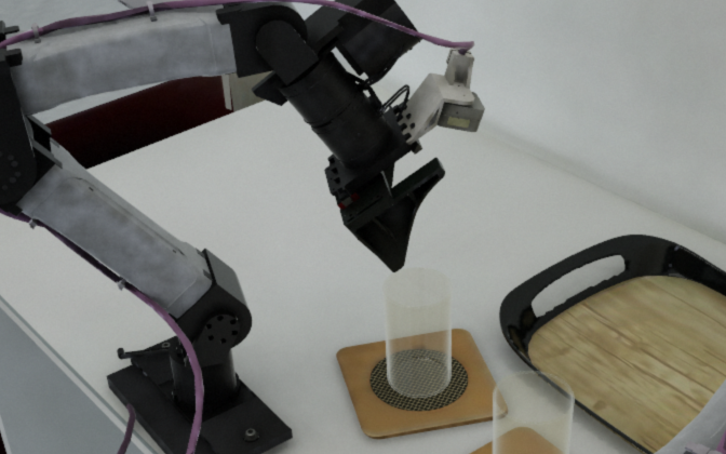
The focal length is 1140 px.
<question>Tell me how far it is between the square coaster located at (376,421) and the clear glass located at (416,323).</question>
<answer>approximately 111 mm</answer>
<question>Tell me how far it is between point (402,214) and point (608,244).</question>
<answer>approximately 373 mm</answer>
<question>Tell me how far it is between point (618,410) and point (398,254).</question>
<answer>approximately 278 mm</answer>
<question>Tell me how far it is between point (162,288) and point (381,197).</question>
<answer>approximately 222 mm</answer>
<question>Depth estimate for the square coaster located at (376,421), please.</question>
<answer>approximately 1128 mm</answer>
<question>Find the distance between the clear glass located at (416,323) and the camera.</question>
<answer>approximately 1100 mm</answer>
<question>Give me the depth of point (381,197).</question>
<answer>approximately 1014 mm</answer>
